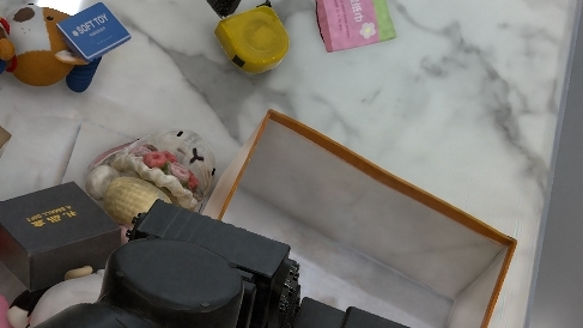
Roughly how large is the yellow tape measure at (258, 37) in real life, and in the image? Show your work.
Real size ≈ 5.2 cm
Endpoints: (226, 54), (282, 26)
Size in the image = sqrt((282 - 226)^2 + (54 - 26)^2) = 63 px
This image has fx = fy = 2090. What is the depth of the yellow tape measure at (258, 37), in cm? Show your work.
Distance = focal length * real size / size in the image = 2090 * 5.2 / 63 = 172.5 cm
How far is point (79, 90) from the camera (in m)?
1.594
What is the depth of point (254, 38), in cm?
166.6
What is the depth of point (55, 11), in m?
1.576
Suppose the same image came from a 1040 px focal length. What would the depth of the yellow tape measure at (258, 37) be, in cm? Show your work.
Distance = focal length * real size / size in the image = 1040 * 5.2 / 63 = 85.8 cm
